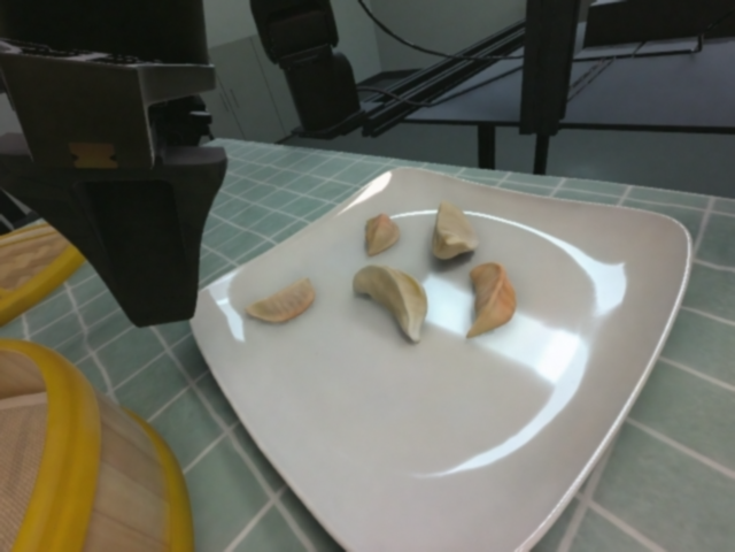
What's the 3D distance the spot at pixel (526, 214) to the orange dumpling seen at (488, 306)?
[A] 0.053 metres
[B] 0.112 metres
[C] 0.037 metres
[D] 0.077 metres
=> [B] 0.112 metres
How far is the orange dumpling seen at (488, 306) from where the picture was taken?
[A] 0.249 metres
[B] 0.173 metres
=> [B] 0.173 metres
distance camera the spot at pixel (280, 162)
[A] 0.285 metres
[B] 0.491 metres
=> [B] 0.491 metres
